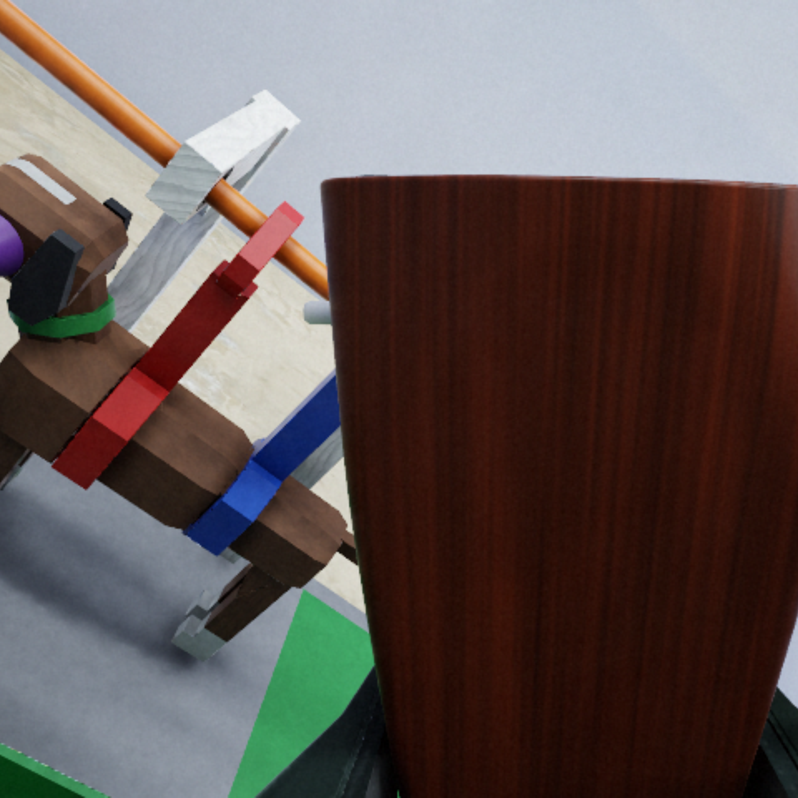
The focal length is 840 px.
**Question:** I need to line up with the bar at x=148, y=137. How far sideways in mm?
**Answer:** 128 to the left

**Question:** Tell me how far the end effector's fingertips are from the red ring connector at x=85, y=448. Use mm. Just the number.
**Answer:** 206

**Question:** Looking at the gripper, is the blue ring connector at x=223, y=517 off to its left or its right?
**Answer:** left

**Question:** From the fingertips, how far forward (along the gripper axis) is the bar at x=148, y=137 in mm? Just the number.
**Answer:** 96

